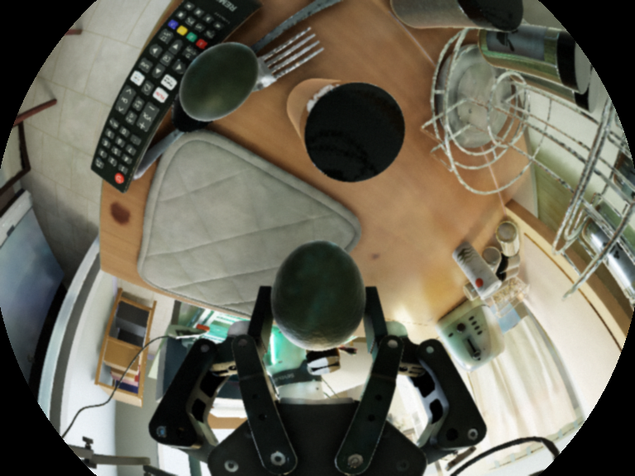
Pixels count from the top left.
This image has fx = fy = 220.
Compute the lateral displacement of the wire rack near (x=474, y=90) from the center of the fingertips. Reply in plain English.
The side-to-side move that centers the gripper on the wire rack near (x=474, y=90) is 147 millimeters to the right.
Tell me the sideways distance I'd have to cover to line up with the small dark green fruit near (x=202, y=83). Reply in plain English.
The lateral offset of the small dark green fruit near (x=202, y=83) from the gripper fingertips is 56 millimeters to the left.
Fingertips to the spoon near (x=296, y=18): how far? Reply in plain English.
Straight-line range from the fingertips to the spoon near (x=296, y=18): 180 millimeters.
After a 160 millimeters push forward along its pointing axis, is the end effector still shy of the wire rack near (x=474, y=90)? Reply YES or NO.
NO
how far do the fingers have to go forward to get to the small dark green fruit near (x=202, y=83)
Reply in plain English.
The axial distance from the jaws to the small dark green fruit near (x=202, y=83) is 6 millimeters.
